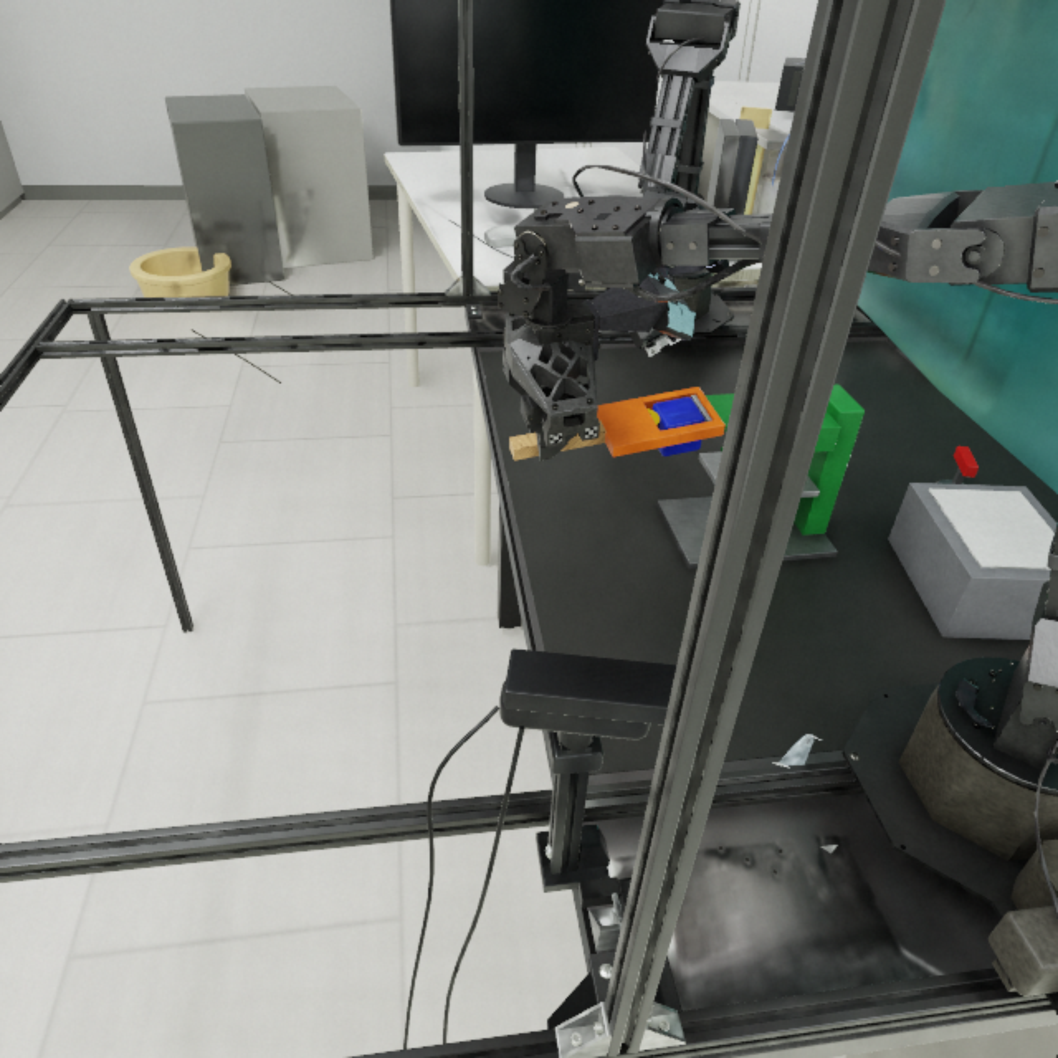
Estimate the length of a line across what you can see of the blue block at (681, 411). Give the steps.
True size: about 4.0 cm
Opposite edges: (659, 416), (698, 409)
Size in the image = sqrt((698 - 659)^2 + (416 - 409)^2) = 40 px
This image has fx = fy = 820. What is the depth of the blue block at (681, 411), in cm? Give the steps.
Depth = focal length * true size / size in the image = 820 * 4.0 / 40 = 82.0 cm
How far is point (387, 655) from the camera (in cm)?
177.3
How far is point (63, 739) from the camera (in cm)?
156.6
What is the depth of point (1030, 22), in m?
1.085
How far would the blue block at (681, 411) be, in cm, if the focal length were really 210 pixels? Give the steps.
Depth = focal length * true size / size in the image = 210 * 4.0 / 40 = 21.0 cm
